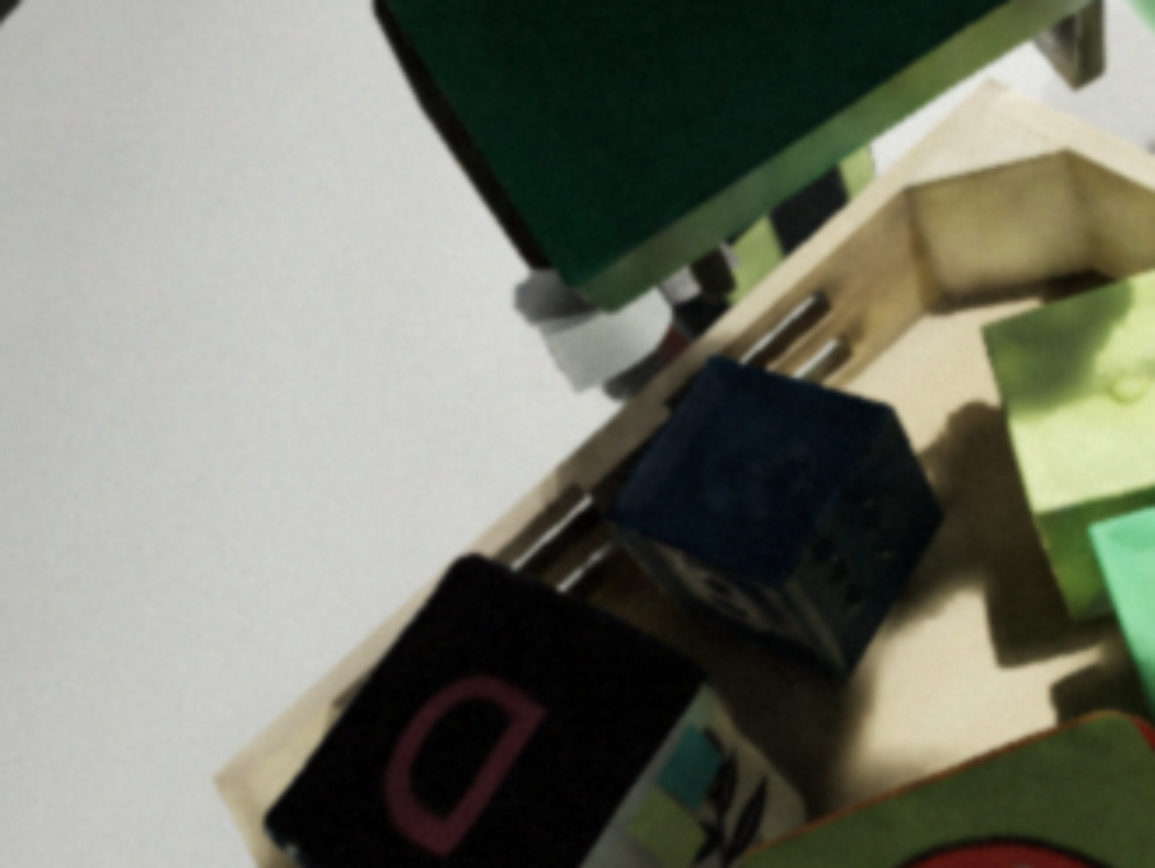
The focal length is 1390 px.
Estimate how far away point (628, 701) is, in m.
0.289
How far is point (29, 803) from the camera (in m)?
0.482
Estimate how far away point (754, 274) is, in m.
0.420
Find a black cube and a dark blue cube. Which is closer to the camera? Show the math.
Black cube: pixel (512, 764), depth: about 29.1 cm
Dark blue cube: pixel (841, 516), depth: about 33.2 cm
Comparison: 29.1 < 33.2
Closer: black cube
